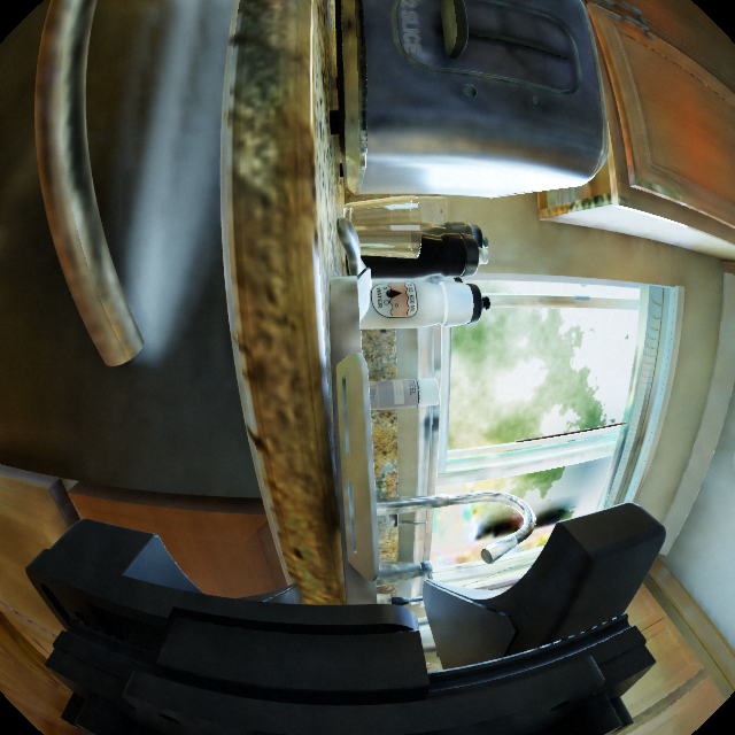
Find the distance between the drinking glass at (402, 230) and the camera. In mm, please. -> 369
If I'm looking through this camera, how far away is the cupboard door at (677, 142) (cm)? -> 35.4
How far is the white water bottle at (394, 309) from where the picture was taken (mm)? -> 503
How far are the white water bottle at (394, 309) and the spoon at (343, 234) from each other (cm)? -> 28.9
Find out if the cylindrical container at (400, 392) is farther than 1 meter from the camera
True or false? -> False.
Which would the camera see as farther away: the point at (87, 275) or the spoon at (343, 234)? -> spoon at (343, 234)
